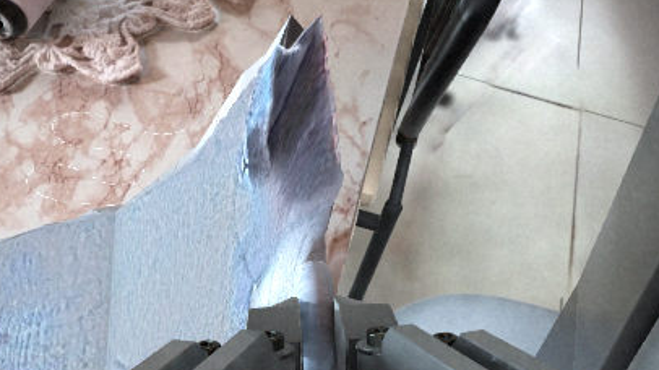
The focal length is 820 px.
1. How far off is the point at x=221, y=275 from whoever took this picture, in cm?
about 31.0 centimeters
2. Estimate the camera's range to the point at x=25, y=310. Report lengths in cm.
about 40.8 centimeters
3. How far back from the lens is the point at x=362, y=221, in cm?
about 101.5 centimeters
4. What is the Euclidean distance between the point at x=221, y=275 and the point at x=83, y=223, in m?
about 0.147 meters
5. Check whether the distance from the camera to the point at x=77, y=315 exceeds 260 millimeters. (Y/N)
Y
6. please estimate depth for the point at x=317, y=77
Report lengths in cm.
about 30.1 centimeters
